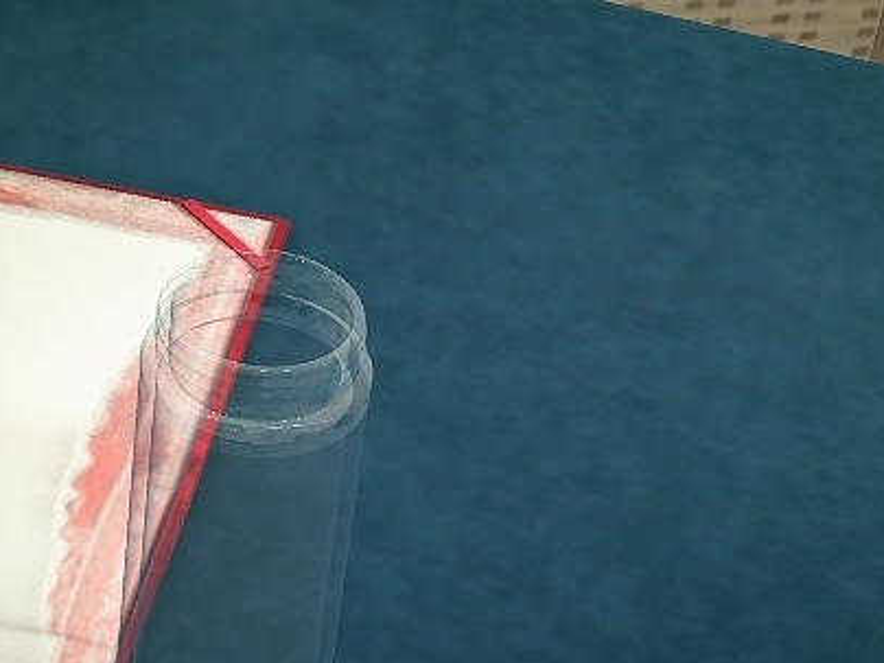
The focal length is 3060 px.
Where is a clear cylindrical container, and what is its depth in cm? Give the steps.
Location: (248, 537)
Edge pixels: (131, 469), (356, 487)
Size in the image = √((356 − 131)² + (487 − 469)²) = 226 px
True size ≈ 6.6 cm
Depth = focal length × true size ÷ size in the image = 3060 × 6.6 ÷ 226 = 89.4 cm
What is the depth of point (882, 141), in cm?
134.9
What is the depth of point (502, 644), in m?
1.06
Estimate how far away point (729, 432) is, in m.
1.17
